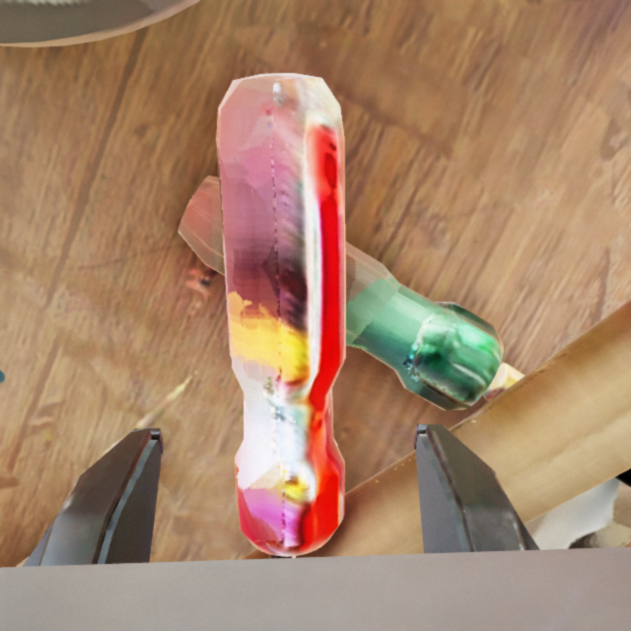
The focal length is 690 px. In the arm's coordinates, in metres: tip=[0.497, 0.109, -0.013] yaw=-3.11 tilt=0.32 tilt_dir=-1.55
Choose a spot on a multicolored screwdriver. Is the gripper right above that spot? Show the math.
Multicolored screwdriver: pixel (294, 276)
Where the gripper would land: (297, 395)
Offset right in the image: about 0.000 m
Offset up in the image: about 0.026 m
Image right, in the arm's axes = (cos(yaw), sin(yaw)) = (cos(-3.11), sin(-3.11)) = (-1.000, -0.032)
Image up, in the arm's axes = (-sin(yaw), cos(yaw)) = (0.032, -1.000)
Move = offset right * image right + offset up * image up = 0.000 * (-1.000, -0.032) + 0.026 * (0.032, -1.000) = (0.001, -0.026) m
Target = tip + move = (0.497, 0.109) + (0.001, -0.026) = (0.498, 0.083) m
Distance to move = sqrt(0.001^2 + (-0.026)^2) = 0.026 m
Lined up (within 0.02 m)? 0.026 >= 0.02, so no
